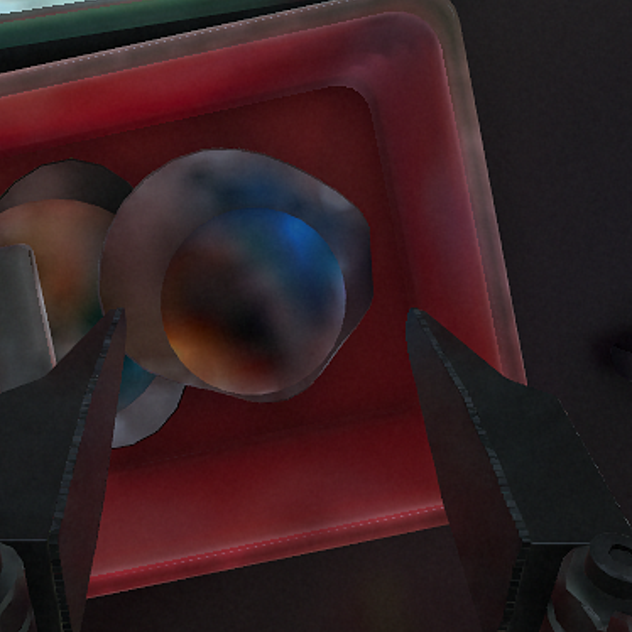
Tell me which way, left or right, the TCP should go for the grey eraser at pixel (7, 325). left
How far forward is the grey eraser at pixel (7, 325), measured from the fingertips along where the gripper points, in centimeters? 2.5 cm
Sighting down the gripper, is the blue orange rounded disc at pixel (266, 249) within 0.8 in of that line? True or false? true
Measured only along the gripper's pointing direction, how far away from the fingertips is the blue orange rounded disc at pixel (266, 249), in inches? 1.7 in
